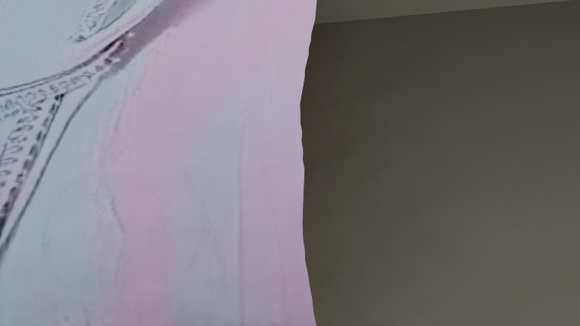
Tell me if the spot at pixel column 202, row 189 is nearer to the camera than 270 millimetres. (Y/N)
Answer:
Y
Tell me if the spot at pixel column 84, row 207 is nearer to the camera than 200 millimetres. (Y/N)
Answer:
Y
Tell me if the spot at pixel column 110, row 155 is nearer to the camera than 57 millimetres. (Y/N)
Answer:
N
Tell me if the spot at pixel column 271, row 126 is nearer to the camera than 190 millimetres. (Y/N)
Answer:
Y
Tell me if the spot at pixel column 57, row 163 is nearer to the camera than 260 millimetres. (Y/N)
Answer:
Y
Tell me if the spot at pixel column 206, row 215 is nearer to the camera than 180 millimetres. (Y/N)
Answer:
Y
